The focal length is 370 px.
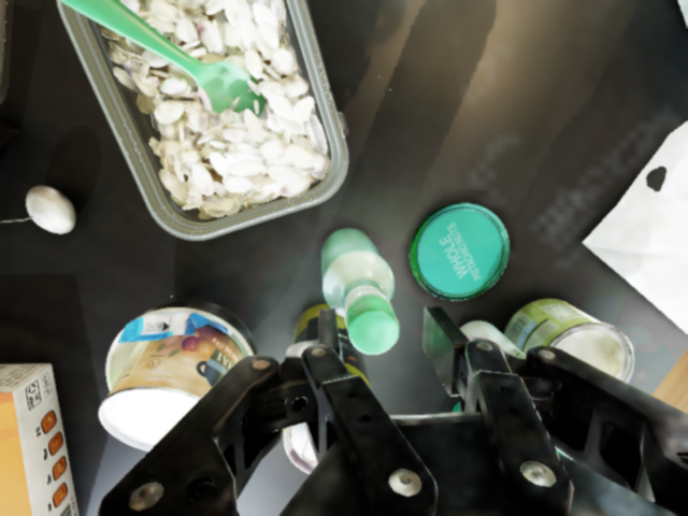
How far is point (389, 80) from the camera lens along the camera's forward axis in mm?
302

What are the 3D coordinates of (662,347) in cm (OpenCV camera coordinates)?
(33.3, 9.4, 38.3)

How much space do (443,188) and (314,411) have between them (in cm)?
25.6

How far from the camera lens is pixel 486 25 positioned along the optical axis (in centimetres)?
29.7

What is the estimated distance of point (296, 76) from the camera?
25.7 centimetres

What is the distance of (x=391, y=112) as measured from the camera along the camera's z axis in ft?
1.010

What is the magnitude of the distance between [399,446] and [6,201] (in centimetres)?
38.1

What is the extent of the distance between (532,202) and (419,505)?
0.329m

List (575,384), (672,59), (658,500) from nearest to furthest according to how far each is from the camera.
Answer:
(658,500) → (575,384) → (672,59)

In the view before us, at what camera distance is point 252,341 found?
11.46 inches

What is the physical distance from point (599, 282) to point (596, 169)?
0.361 ft

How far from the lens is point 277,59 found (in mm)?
254

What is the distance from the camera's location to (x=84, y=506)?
1.253 feet

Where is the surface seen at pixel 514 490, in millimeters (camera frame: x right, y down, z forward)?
(31, 43, 67)

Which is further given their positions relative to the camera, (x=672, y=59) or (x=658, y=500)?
(x=672, y=59)

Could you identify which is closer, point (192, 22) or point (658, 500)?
point (658, 500)

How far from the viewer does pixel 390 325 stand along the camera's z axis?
6.85 inches
